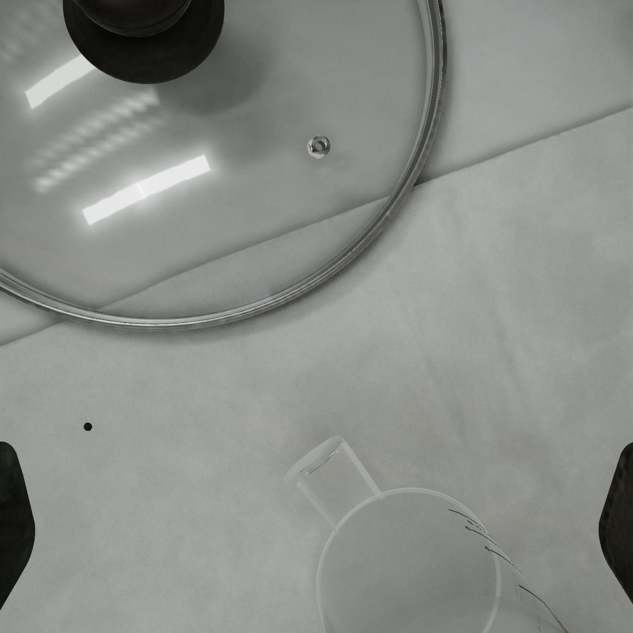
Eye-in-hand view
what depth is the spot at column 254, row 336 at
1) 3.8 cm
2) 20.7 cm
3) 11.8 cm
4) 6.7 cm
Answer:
2) 20.7 cm
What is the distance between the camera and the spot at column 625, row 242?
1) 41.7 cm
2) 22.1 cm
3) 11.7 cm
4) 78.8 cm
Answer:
2) 22.1 cm
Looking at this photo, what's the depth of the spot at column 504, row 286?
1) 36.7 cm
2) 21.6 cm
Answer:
2) 21.6 cm
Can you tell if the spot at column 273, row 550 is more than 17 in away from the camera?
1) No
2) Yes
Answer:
1) No
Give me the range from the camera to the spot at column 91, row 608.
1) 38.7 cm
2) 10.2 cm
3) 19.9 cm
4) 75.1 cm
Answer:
3) 19.9 cm
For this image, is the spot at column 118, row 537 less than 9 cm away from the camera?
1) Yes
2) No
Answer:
2) No
